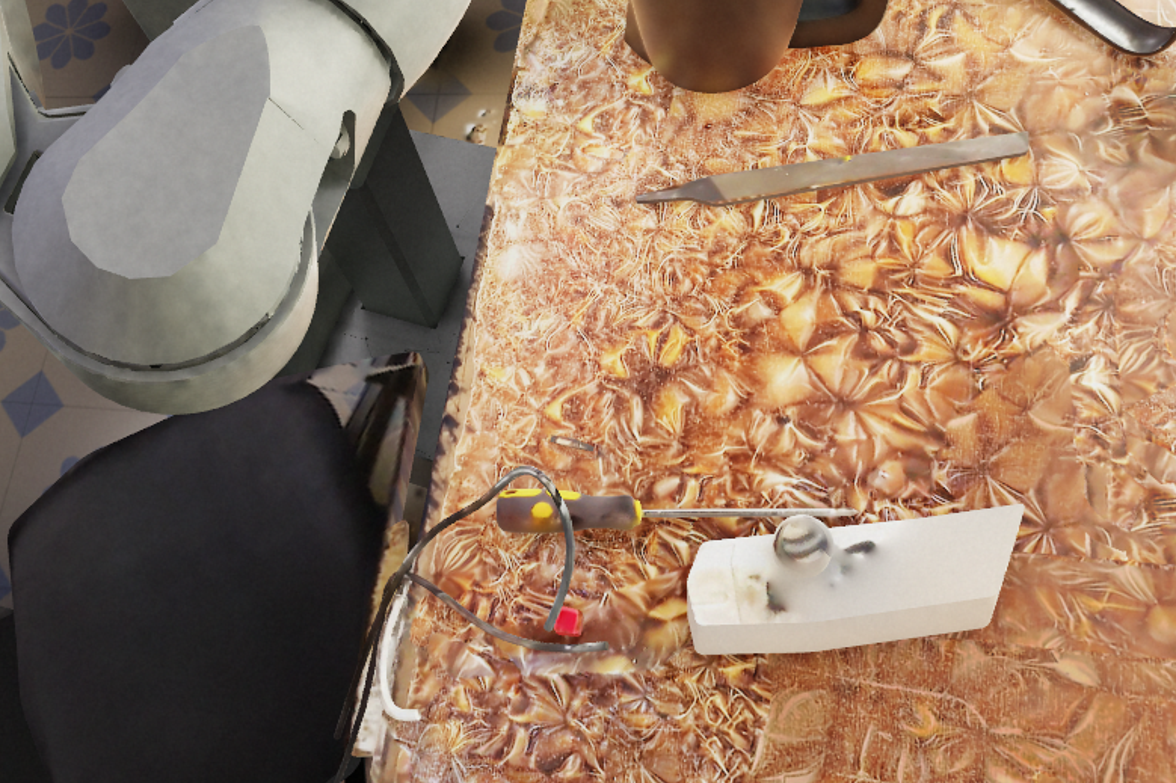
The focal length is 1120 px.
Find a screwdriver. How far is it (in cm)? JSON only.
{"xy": [597, 507], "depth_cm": 79.7}
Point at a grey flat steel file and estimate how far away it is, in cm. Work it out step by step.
Pixel: (921, 163)
Opposite edges: (637, 202), (1028, 146)
Size in pixels = sqrt((1028 - 637)^2 + (202 - 146)^2) = 395 px
Physical size ≈ 29.5 cm
Distance from the camera = focal length * physical size / size in pixels = 1120 * 29.5 / 395 = 83.6 cm
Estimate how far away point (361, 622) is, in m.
1.188
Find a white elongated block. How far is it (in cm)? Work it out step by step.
Pixel: (808, 604)
Opposite edges: (687, 589), (1005, 573)
Size in pixels = sqrt((1005 - 687)^2 + (589 - 573)^2) = 318 px
Physical size ≈ 20.0 cm
Distance from the camera = focal length * physical size / size in pixels = 1120 * 20.0 / 318 = 70.4 cm
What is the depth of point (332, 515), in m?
1.223
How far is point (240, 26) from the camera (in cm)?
42.0
